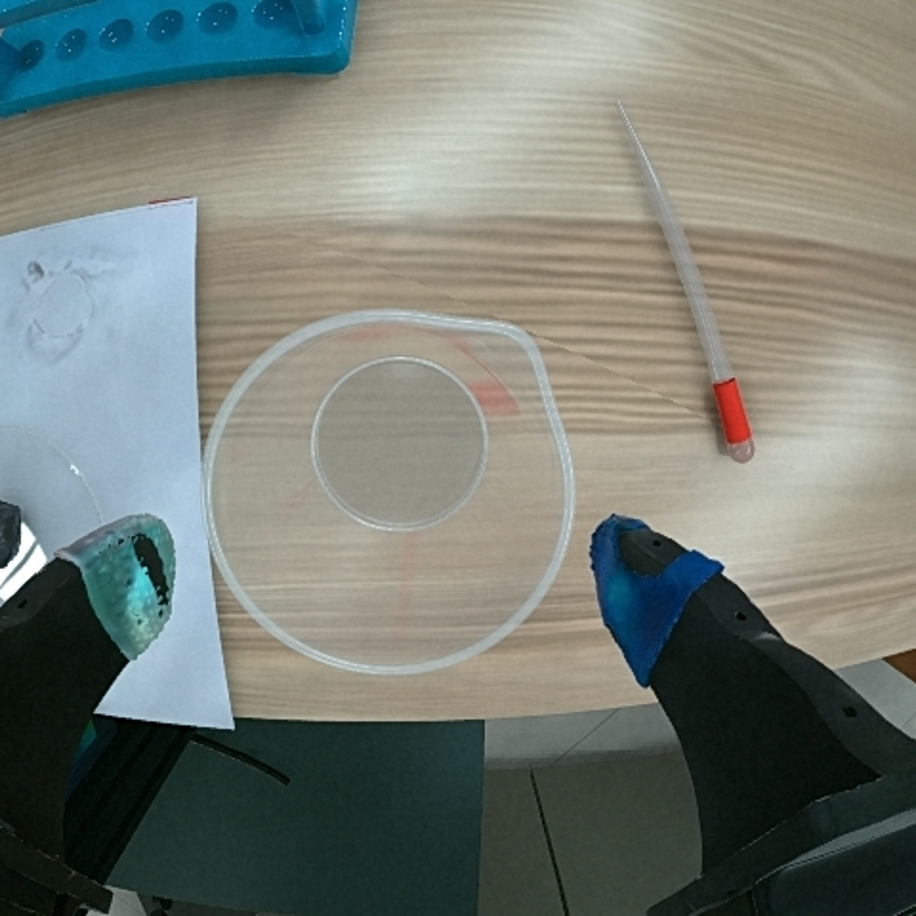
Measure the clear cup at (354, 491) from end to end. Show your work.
Physical size ≈ 7.7 cm
Endpoints: (200, 491), (576, 491)
Size in pixels = 576 - 200 = 376 px
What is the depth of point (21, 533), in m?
0.209
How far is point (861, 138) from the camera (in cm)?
18.8
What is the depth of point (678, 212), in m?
0.196
